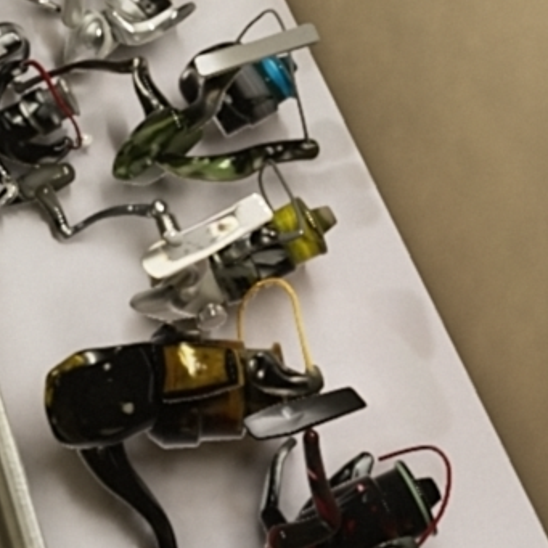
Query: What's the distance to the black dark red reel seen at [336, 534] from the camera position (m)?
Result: 0.503 m
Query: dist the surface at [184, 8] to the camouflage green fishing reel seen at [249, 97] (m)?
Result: 0.080 m
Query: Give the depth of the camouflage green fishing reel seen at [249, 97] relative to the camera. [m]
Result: 0.603 m
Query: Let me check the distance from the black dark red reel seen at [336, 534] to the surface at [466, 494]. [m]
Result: 0.098 m
